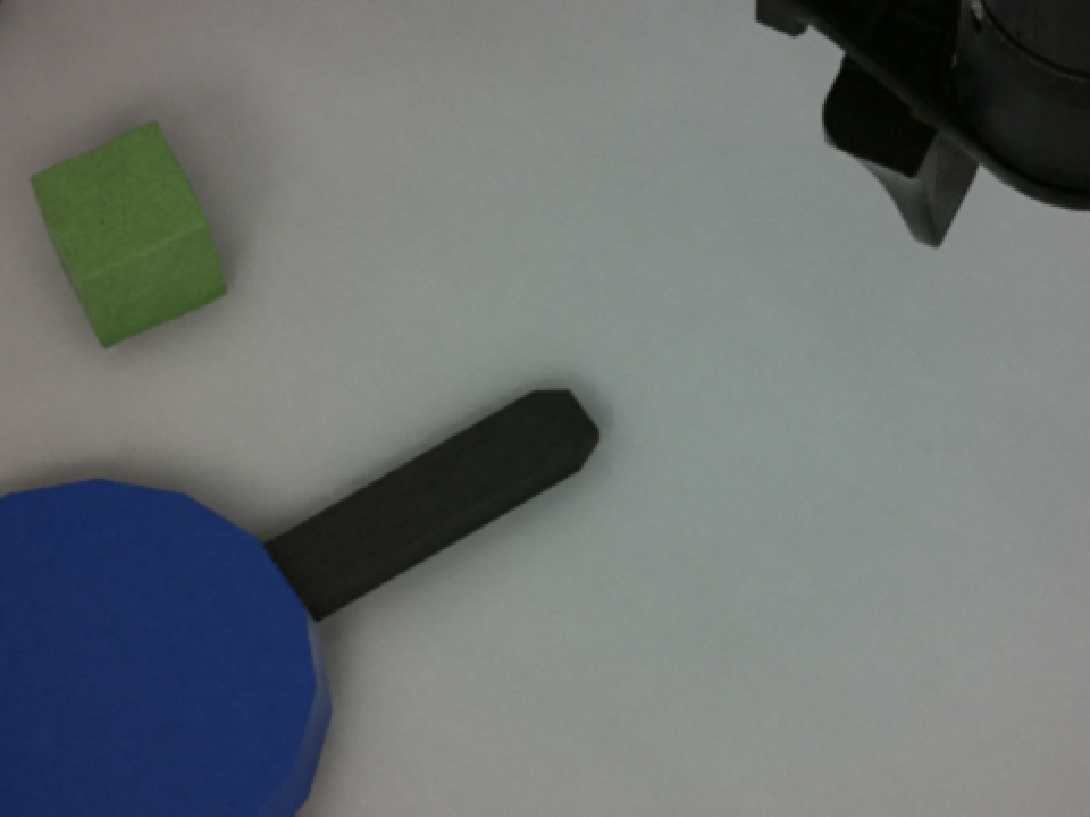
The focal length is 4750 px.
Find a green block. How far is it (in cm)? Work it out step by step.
Location: (160, 250)
Endpoints: (91, 149), (169, 319)
Size in the image = sqrt((169 - 91)**2 + (319 - 149)**2) = 187 px
Actual size ~ 4.6 cm
Distance = focal length * actual size / size in the image = 4750 * 4.6 / 187 = 116.8 cm
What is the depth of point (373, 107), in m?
1.199
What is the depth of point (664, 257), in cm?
117.3
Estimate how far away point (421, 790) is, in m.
1.108
